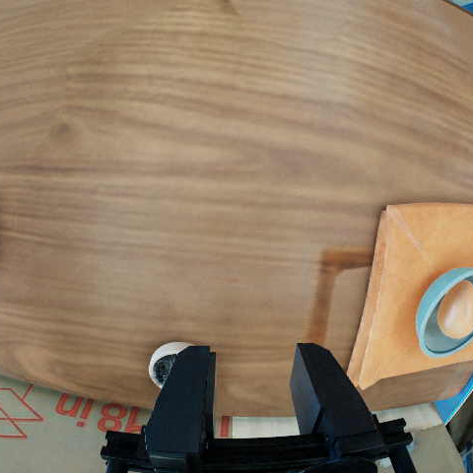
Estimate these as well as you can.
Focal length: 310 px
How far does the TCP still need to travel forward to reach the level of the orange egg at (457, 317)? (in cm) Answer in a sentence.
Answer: The orange egg at (457, 317) is 3.7 cm ahead.
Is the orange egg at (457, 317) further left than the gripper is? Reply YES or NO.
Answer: NO
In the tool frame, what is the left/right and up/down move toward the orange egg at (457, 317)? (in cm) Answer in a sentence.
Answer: The in-plane displacement from the gripper axis to the orange egg at (457, 317) amounts to 13.9 cm to the right and 1.8 cm down.
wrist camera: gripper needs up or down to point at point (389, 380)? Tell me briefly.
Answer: Looks like down.
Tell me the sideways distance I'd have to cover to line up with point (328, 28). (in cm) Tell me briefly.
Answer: 4.3 cm to the right or so.
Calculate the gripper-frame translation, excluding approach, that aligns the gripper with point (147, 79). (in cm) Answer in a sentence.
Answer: Move 5.2 cm to the left and 11.1 cm up to align with point (147, 79).
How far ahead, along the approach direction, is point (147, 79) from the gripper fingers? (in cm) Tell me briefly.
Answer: About 7.5 cm along the axis.
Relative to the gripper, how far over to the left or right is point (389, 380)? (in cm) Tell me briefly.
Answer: 13.1 cm to the right.
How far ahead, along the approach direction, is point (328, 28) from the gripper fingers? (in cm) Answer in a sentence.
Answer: That'd be 7.6 cm.
